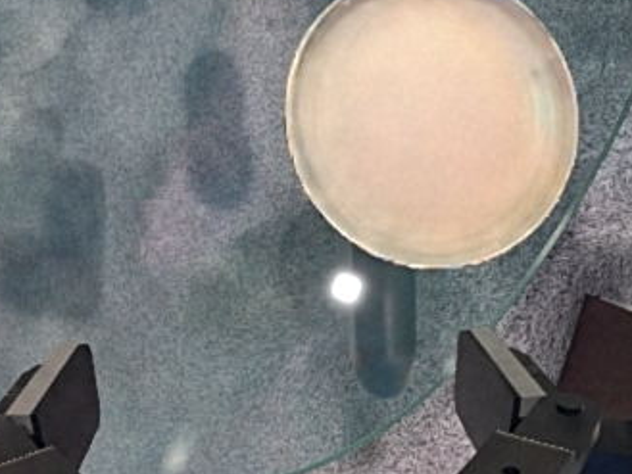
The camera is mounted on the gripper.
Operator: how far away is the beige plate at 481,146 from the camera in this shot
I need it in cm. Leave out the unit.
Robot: 42
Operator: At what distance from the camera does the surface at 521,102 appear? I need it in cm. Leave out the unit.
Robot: 42
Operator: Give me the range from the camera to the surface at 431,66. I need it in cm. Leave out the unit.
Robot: 41
